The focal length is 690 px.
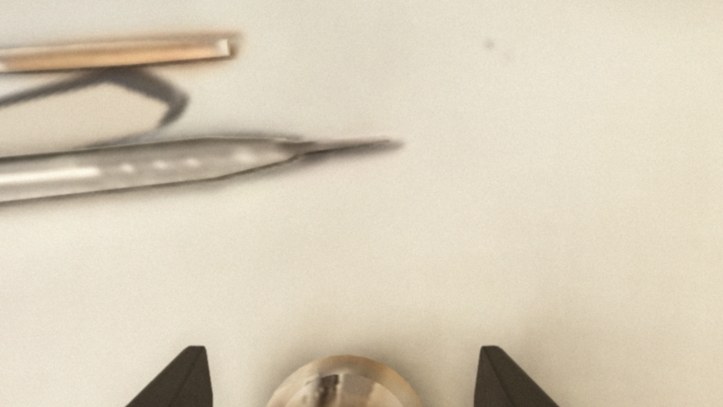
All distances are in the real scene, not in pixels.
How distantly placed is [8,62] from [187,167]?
2.09 inches

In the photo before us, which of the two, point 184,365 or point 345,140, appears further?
point 345,140

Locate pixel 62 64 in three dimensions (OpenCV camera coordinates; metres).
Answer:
(-0.072, -0.033, 0.163)

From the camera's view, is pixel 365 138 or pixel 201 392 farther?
pixel 365 138

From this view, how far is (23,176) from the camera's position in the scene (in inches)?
5.82

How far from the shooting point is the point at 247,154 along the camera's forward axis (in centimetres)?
15.4

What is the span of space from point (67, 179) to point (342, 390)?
83mm

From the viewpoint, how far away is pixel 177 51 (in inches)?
6.42

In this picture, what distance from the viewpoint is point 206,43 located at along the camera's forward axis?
0.536 feet

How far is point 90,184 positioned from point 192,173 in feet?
0.073

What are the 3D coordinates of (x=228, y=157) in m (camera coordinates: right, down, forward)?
(-0.030, -0.010, 0.153)

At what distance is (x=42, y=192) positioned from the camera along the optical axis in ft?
0.493

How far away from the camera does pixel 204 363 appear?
112 millimetres

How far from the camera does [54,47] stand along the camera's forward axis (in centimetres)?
16.3

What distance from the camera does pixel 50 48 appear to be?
0.163 meters
